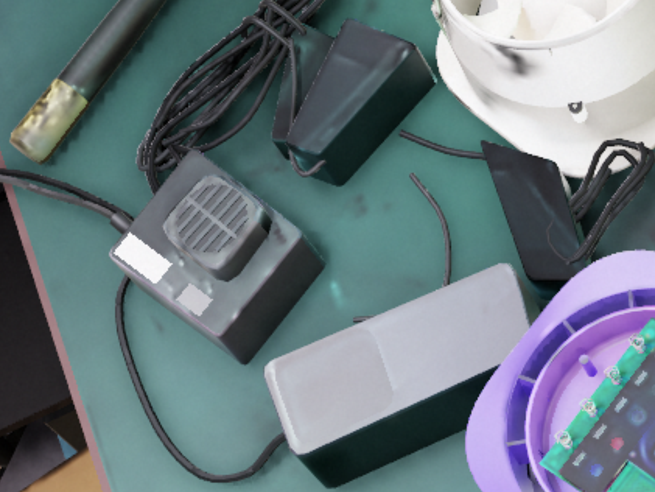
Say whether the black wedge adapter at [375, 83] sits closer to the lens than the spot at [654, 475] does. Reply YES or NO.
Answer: NO.
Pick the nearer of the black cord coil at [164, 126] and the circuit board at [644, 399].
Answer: circuit board
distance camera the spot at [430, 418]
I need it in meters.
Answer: 1.35
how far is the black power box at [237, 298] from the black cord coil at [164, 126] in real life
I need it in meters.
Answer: 0.13
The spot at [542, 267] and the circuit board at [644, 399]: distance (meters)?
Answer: 0.14
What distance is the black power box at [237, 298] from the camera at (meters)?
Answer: 1.39
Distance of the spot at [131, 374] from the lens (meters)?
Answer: 1.44
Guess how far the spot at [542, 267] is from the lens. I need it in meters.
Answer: 1.37
